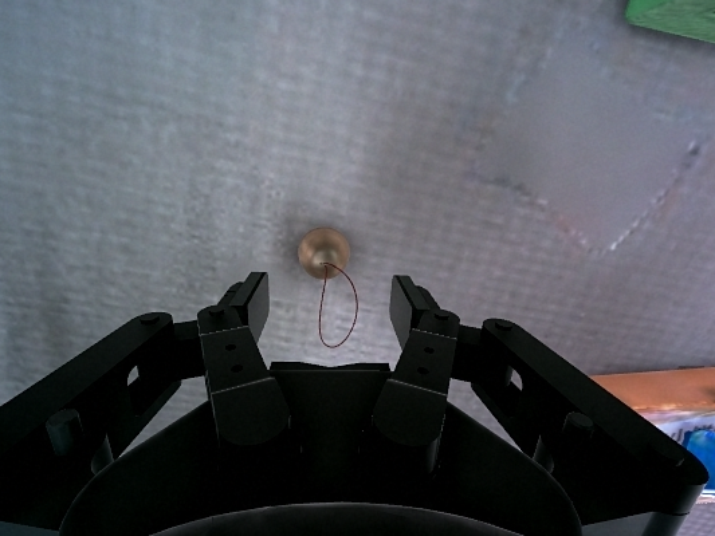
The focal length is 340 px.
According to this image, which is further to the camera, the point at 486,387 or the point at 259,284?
the point at 259,284

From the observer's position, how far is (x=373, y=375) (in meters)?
0.083

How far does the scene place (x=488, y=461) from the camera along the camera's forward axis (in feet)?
0.203

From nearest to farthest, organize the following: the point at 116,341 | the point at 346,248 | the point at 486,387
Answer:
the point at 116,341
the point at 486,387
the point at 346,248

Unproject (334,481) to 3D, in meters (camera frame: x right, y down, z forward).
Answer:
(-0.004, 0.036, 0.056)

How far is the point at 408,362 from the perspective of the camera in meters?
0.079

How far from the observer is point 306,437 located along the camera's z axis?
2.51 inches

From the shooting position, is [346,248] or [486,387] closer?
[486,387]

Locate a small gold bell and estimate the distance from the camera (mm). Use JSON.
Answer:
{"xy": [329, 260], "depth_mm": 184}

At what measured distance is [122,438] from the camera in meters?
0.083

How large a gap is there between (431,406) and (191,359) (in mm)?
77

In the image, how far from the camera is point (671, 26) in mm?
169

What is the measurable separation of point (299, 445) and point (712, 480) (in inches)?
12.29

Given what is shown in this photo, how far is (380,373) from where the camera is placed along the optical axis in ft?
0.276

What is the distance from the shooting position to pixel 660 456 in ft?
0.208

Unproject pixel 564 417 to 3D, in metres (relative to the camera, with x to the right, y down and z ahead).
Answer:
(0.047, 0.034, 0.079)

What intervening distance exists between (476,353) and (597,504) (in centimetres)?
4.8

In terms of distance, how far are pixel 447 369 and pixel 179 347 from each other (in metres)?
0.078
